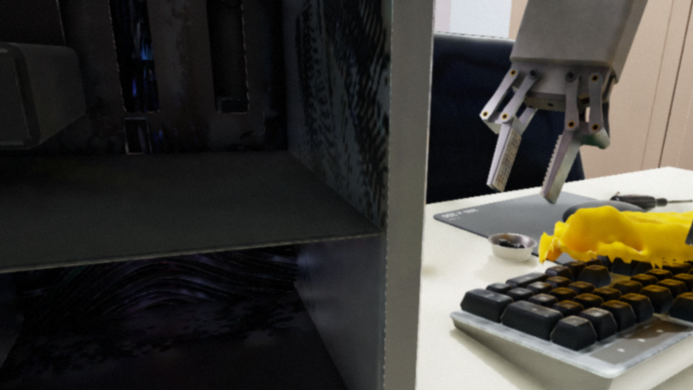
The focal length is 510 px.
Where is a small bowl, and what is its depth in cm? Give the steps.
Pixel: (522, 240)
Endpoints: (491, 247), (535, 247)
Size in the image = 535 - 491 = 44 px
Real size ≈ 3.9 cm
Depth = focal length × real size / size in the image = 510 × 3.9 / 44 = 45.2 cm
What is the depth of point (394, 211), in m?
0.177
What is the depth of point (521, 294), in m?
0.320
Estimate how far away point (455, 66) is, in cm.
70.1
